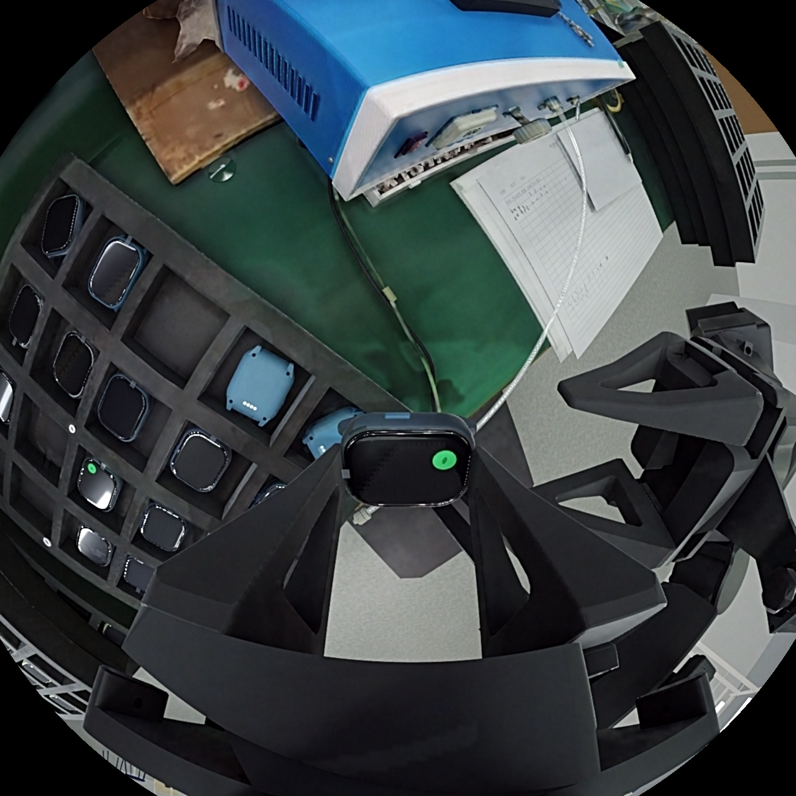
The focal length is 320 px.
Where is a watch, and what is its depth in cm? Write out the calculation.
Location: (385, 454)
Opposite edges: (341, 459), (472, 459)
Size in pixels = 472 − 341 = 131 px
Physical size ≈ 4.3 cm
Depth = focal length × physical size / size in pixels = 320 × 4.3 / 131 = 10.5 cm
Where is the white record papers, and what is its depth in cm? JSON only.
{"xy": [498, 226], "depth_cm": 24.6}
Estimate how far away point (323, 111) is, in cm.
10.9
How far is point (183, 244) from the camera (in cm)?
14.9
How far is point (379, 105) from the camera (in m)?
0.081
